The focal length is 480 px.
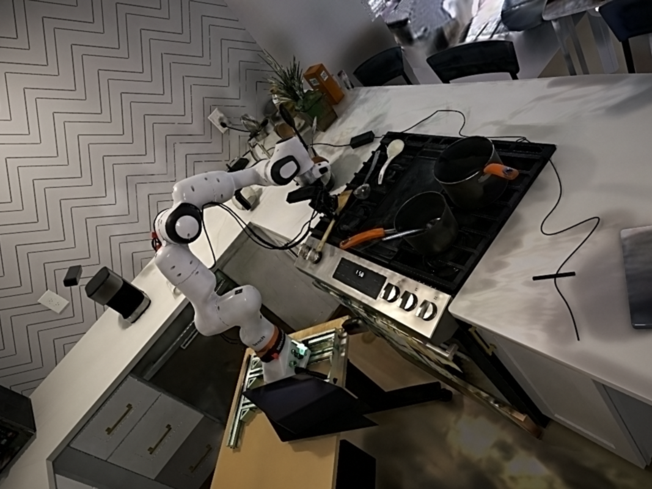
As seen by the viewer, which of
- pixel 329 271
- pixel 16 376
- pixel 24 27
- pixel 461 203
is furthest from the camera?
pixel 16 376

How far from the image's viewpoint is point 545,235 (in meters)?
1.25

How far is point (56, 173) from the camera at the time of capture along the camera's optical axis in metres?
2.40

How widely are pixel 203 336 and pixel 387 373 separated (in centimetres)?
93.9

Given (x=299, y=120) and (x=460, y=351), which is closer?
(x=460, y=351)

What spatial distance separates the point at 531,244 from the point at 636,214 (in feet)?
0.82

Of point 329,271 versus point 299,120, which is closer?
point 329,271

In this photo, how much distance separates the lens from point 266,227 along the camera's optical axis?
2184 mm

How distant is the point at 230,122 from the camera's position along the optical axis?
2.80 m

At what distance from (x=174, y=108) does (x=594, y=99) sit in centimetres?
204.6

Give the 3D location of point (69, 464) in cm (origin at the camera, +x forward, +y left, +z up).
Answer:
(216.5, 113.5, -97.5)

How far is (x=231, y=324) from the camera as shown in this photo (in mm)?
1568

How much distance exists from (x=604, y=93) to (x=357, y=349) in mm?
1742

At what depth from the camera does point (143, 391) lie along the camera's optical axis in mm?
2248

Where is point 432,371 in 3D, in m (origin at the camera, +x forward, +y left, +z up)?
(2.089, -0.472, -0.560)

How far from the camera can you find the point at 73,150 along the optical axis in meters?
2.41

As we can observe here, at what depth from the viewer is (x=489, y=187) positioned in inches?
53.10
